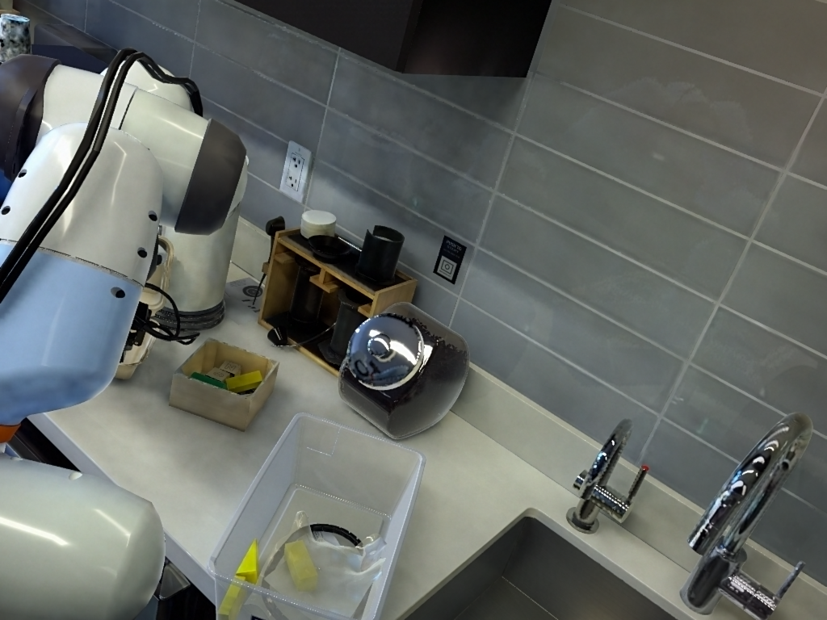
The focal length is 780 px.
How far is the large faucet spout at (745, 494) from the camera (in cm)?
93.8
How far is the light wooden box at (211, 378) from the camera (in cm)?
128.4
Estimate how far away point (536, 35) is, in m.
1.196
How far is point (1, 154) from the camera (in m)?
0.612
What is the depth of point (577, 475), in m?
1.316
